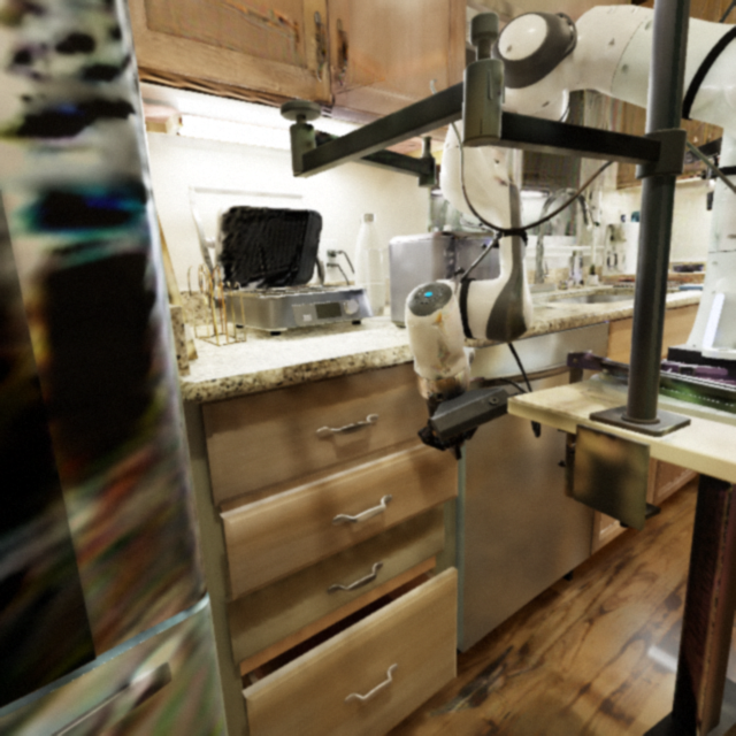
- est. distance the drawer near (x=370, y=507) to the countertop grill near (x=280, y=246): 72cm
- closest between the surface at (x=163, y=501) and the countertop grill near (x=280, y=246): the surface at (x=163, y=501)
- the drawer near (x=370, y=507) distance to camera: 79cm
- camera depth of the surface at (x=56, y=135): 36cm
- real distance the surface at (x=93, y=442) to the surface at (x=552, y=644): 134cm
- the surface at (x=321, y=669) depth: 78cm
